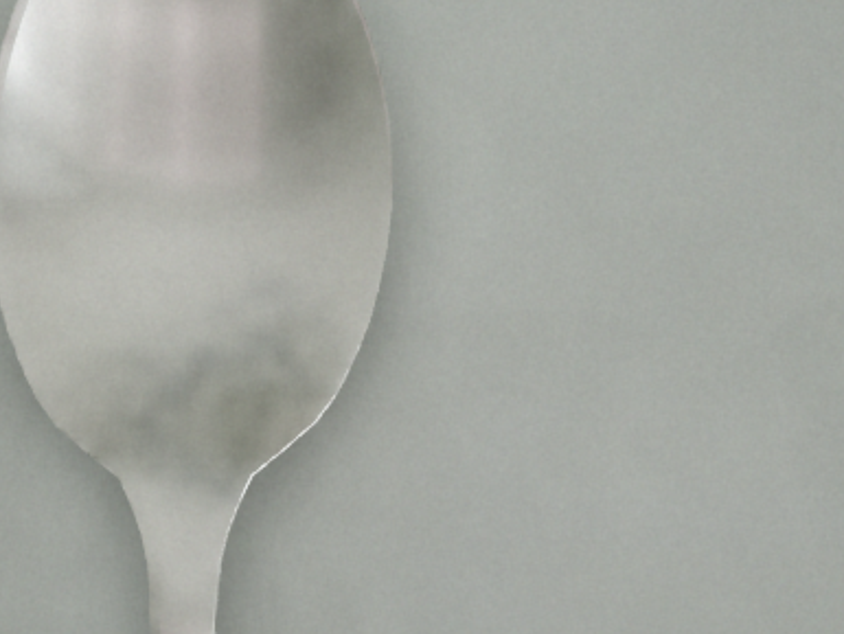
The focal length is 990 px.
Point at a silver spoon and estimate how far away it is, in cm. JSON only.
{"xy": [106, 156], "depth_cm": 11.2}
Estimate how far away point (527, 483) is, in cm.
12.6
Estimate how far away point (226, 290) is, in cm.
10.9
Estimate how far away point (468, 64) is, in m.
0.14
